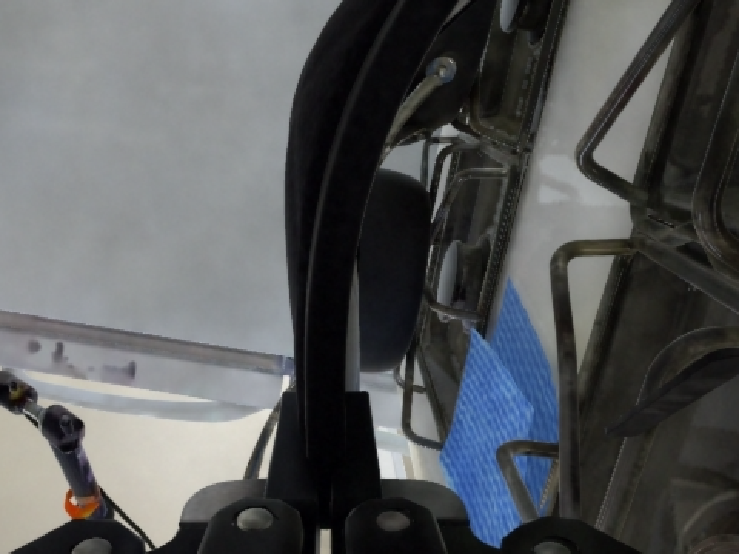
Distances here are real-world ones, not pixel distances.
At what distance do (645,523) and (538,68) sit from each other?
0.889 feet

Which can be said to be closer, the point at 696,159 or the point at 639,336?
the point at 696,159

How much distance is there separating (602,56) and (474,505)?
25.7 cm

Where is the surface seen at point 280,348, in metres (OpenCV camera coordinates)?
(-0.101, 0.082, 0.834)

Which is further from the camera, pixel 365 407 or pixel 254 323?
pixel 254 323

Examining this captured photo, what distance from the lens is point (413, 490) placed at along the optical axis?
107 mm

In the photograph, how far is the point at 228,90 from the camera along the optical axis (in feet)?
2.469

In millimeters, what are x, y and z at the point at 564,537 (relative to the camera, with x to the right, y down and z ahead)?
(23, 31, 88)

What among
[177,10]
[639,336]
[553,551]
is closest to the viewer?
[553,551]

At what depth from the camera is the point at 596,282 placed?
1.090 ft

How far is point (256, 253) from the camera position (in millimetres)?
801

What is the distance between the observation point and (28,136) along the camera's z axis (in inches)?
29.71

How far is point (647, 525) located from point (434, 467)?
0.268m

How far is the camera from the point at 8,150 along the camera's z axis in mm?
757

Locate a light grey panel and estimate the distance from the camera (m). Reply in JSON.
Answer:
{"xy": [213, 371], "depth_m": 0.837}

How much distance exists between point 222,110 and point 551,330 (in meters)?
0.495

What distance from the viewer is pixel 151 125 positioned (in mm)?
758

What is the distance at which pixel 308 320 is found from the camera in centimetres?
10.3
